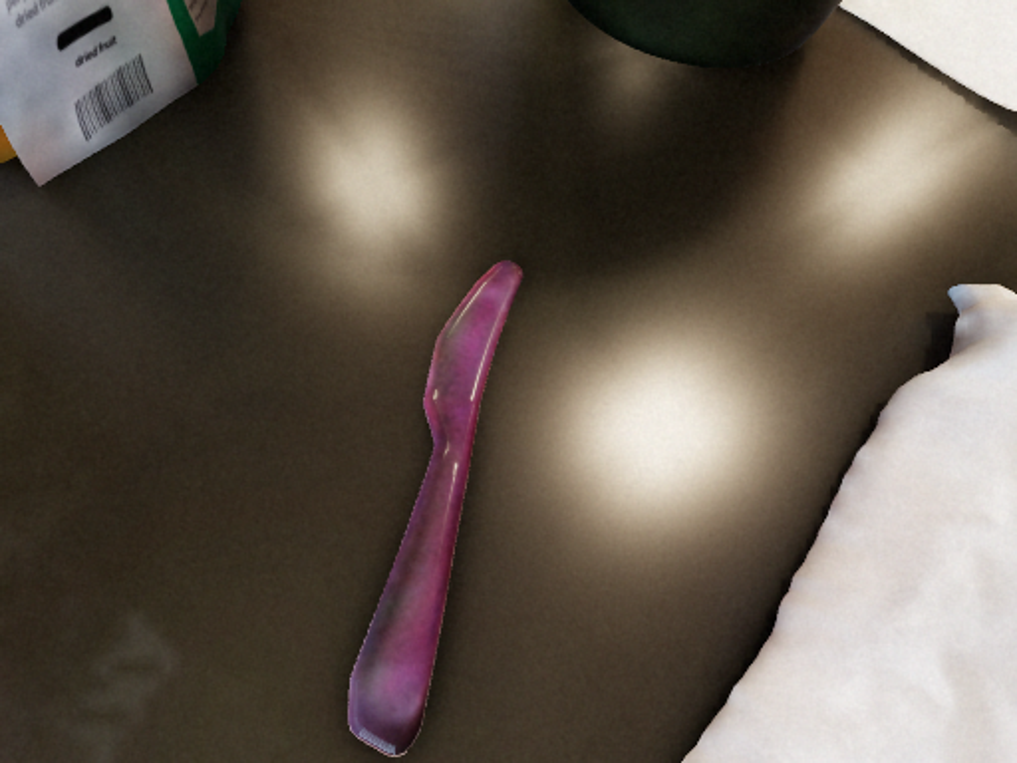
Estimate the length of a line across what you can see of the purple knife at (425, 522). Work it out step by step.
Real size ≈ 16.5 cm
Edges: (375, 748), (481, 278)
Size in pixels = √((481 − 375)² + (748 − 278)²) = 482 px
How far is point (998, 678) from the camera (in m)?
0.18
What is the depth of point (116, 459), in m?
0.20
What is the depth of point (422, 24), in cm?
31.2
